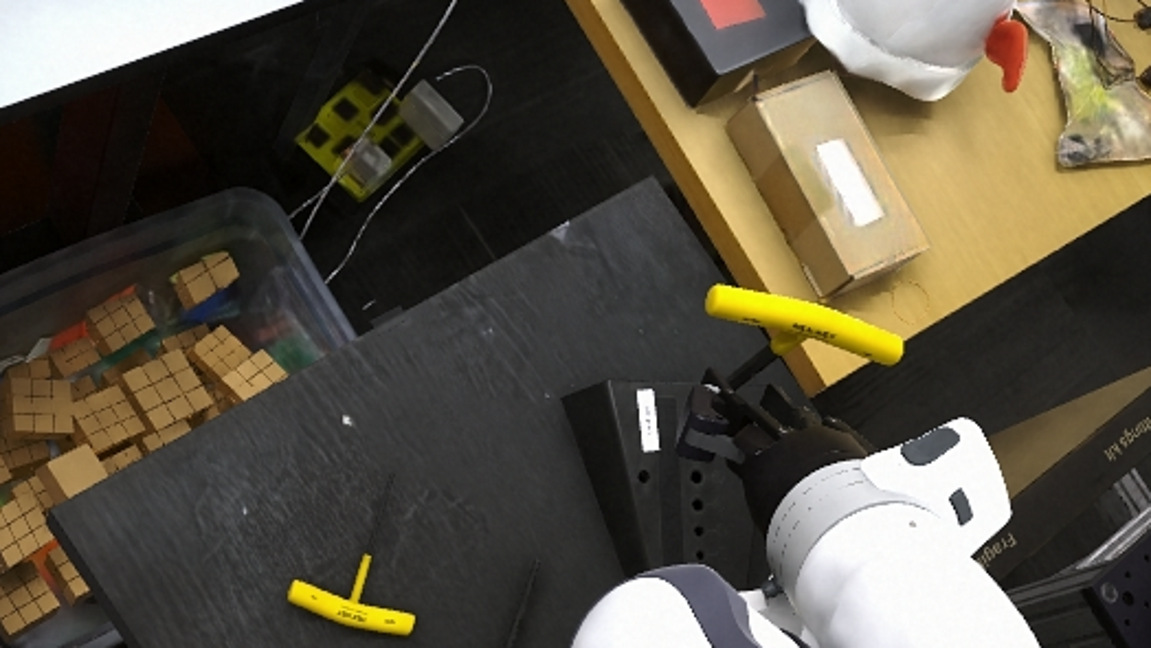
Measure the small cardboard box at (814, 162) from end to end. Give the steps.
Real span ≈ 16.5 cm
Edges: (772, 87), (878, 278)
Span in pixels = √((878 - 772)² + (278 - 87)²) = 218 px
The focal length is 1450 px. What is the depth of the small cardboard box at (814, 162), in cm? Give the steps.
Distance from the camera = focal length · real span / span in pixels = 1450 · 16.5 / 218 = 109.7 cm
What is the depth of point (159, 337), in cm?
165.3
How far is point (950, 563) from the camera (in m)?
0.672
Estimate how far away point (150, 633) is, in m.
0.844
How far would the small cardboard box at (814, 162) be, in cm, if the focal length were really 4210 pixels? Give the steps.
Distance from the camera = focal length · real span / span in pixels = 4210 · 16.5 / 218 = 318.6 cm
